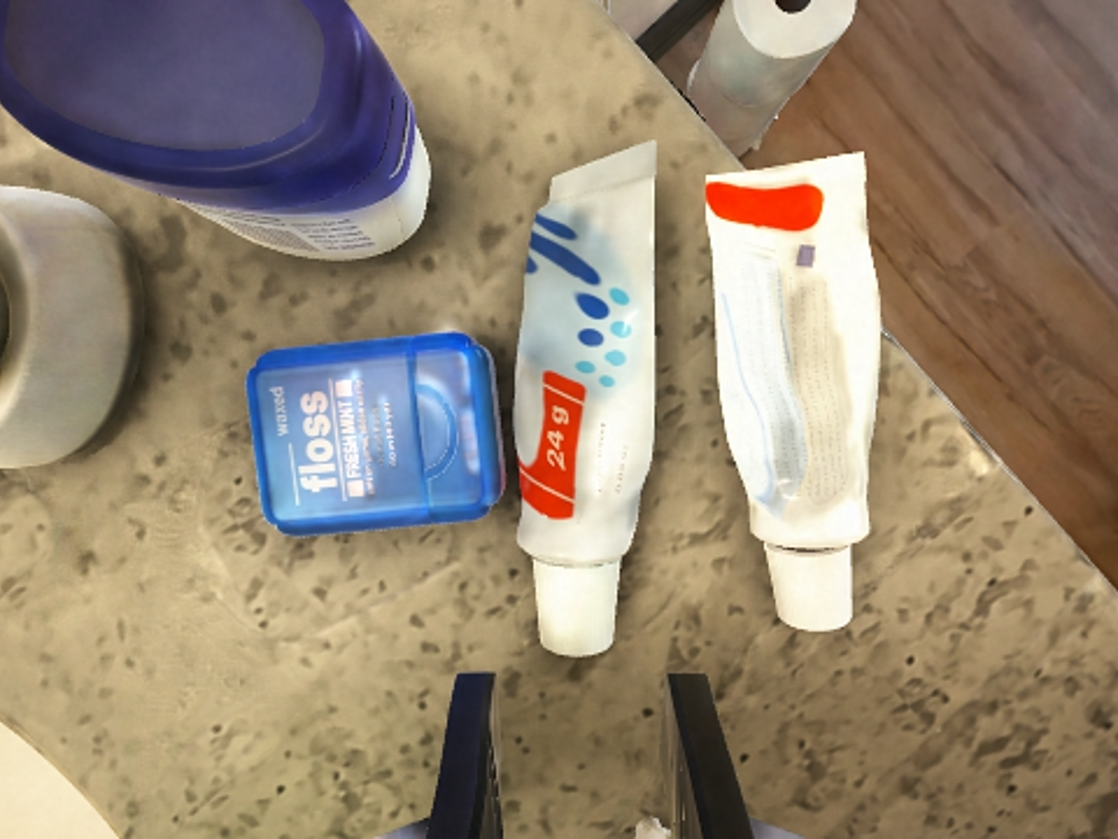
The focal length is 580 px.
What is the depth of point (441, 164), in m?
0.135
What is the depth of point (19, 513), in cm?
14.0
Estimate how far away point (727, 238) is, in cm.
13.2
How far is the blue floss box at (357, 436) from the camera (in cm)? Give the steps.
Physical size: about 5.2 cm
Endpoints: (253, 447), (500, 422)
Apparent size = sqrt((500 - 253)^2 + (447 - 422)^2) = 248 px
Distance from the camera = focal length * physical size / apparent size = 580 * 5.2 / 248 = 12.2 cm
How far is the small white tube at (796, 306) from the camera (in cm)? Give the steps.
Physical size: about 8.4 cm
Endpoints: (786, 165), (814, 552)
Apparent size = sqrt((814 - 786)^2 + (552 - 165)^2) = 388 px
Distance from the camera = focal length * physical size / apparent size = 580 * 8.4 / 388 = 12.6 cm
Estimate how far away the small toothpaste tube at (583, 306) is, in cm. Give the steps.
Physical size: about 8.2 cm
Endpoints: (582, 565), (585, 165)
Apparent size = sqrt((585 - 582)^2 + (565 - 165)^2) = 400 px
Distance from the camera = focal length * physical size / apparent size = 580 * 8.2 / 400 = 11.9 cm
